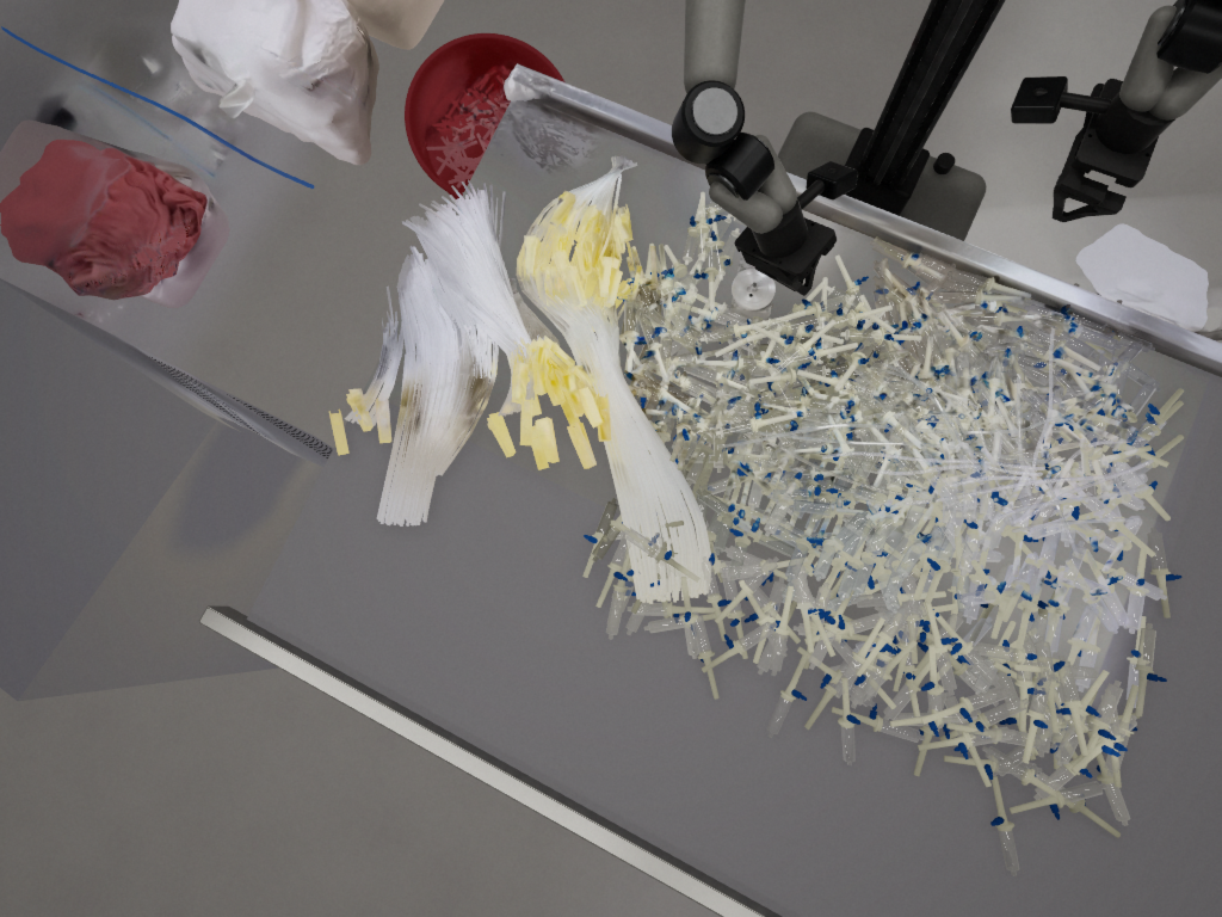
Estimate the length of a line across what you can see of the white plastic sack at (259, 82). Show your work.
Actual size ≈ 48.7 cm
Opposite edges: (194, 82), (376, 82)
Apparent size = 376 − 194 = 182 px
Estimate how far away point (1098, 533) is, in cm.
83.7
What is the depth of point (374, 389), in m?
0.96
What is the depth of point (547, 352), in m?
0.89
